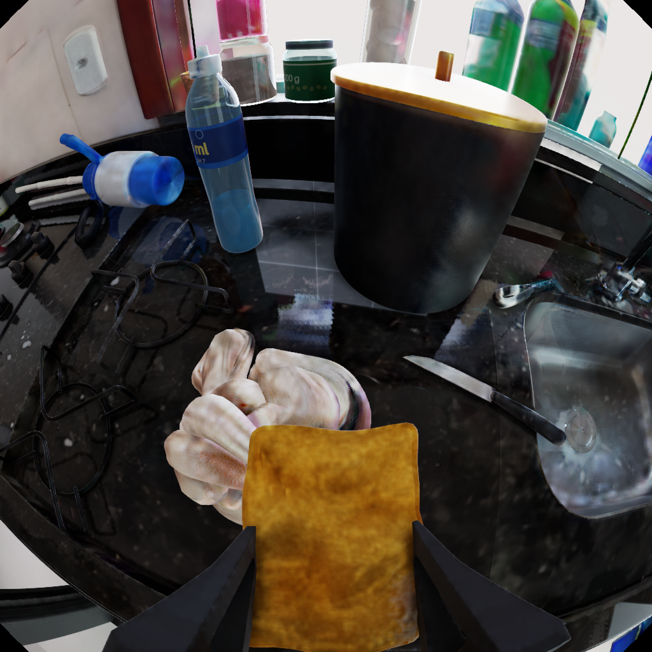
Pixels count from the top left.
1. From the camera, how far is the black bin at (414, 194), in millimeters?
I'd say 202 mm.
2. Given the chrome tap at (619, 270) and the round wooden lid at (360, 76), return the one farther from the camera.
The chrome tap is further away.
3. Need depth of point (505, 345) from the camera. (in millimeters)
294 mm.
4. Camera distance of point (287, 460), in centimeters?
The camera is 11.5 cm from point (287, 460).
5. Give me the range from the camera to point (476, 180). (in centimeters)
That's 17.9 cm.
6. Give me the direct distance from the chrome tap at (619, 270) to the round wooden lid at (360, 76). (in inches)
18.2 in
